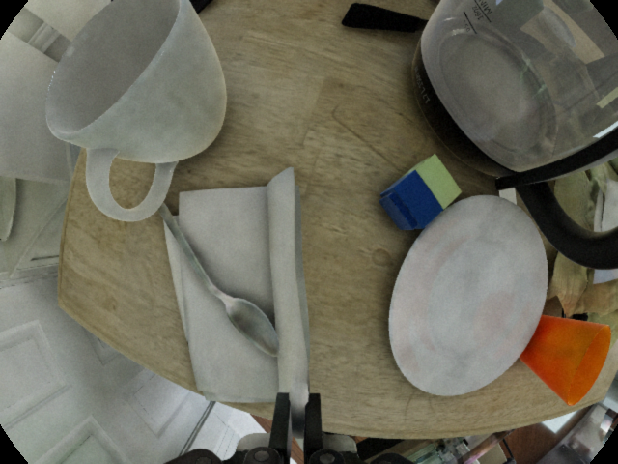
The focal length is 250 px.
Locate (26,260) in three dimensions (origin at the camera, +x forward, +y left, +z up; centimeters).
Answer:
(29.9, 63.4, -6.4)

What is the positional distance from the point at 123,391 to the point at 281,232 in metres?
0.946

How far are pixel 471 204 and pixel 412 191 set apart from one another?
6.0 centimetres

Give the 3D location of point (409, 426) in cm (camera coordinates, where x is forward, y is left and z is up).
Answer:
(17.8, -9.8, -18.9)

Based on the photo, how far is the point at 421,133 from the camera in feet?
0.576

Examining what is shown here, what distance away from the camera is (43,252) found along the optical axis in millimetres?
346

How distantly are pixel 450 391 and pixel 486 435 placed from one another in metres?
0.292

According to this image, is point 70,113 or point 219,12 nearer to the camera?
point 70,113

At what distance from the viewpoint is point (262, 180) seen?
17.7 centimetres

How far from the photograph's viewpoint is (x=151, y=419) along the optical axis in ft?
1.964

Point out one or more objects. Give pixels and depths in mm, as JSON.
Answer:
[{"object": "white plate", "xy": [460, 328], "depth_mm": 172}, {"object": "silver spoon", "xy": [256, 321], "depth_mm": 173}, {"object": "white cup", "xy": [123, 84], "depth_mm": 123}, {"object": "orange cup", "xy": [547, 353], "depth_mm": 130}]

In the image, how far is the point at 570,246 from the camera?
0.318 ft

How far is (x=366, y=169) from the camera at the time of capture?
17.6cm

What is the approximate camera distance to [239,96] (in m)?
0.176

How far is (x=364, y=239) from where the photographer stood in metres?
0.177

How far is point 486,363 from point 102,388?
96.4 cm

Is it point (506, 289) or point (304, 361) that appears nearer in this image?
point (304, 361)

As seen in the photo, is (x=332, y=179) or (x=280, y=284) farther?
(x=332, y=179)
